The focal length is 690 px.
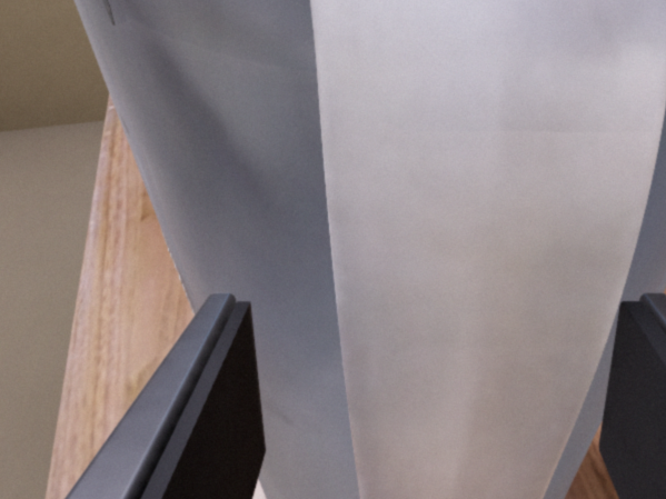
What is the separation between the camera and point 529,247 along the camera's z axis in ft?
0.211

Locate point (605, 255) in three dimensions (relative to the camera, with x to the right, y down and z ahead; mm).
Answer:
(26, 1, 65)

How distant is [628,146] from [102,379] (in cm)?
32.5

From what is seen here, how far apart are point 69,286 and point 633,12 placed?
5.754 ft

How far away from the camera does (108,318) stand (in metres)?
0.377

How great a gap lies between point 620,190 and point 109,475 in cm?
5.6

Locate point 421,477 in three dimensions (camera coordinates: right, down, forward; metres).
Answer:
(0.013, 0.032, 0.095)

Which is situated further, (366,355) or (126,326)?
(126,326)

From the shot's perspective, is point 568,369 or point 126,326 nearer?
point 568,369

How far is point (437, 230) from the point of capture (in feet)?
0.211

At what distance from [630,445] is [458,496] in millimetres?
26

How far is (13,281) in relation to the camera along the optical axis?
5.617 ft

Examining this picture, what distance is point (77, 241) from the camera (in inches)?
71.28

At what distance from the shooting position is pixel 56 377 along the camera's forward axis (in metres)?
1.481

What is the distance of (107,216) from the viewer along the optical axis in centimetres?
44.3

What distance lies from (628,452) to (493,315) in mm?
44

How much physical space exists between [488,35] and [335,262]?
25 mm

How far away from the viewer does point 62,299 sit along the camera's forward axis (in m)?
1.656

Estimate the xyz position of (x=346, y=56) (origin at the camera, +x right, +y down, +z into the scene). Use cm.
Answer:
(0.1, -1.6, 6.0)

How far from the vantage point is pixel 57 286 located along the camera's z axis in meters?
1.691
